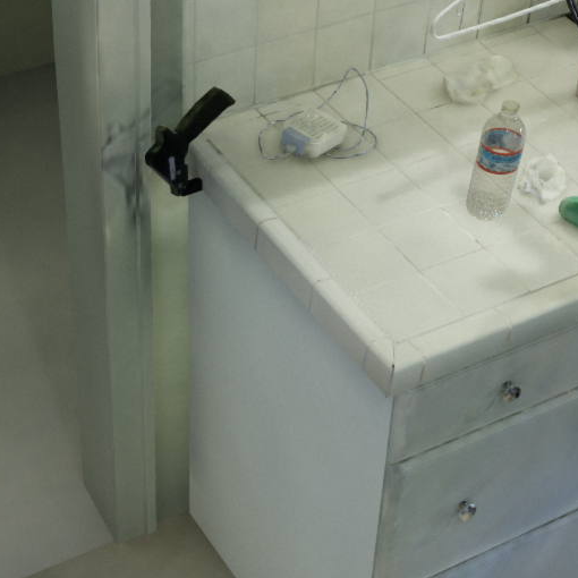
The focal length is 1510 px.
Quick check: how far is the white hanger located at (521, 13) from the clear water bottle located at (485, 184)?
25cm

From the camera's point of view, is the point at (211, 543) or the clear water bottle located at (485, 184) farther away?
the point at (211, 543)

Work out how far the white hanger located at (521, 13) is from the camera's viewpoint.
216cm

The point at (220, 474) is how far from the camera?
275cm

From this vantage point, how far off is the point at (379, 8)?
246cm

